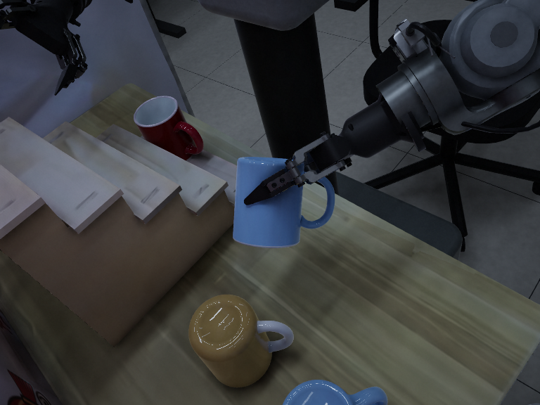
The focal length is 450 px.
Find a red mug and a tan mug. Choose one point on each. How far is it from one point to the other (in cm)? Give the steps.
Red mug: at (163, 124), depth ≈ 73.8 cm
Tan mug: at (234, 337), depth ≈ 51.3 cm
Difference in the image plane ≈ 31.1 cm
Depth difference = 73.8 - 51.3 = 22.5 cm
Distance = sqrt(difference in the image plane^2 + depth difference^2) = sqrt(31.1^2 + 22.5^2) = 38.4 cm
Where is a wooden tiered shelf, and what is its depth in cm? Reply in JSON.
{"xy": [136, 209], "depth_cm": 58.4}
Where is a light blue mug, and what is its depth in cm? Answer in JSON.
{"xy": [254, 225], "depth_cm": 49.6}
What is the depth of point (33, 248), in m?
0.491
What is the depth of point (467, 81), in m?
0.429
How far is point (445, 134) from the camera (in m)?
1.210
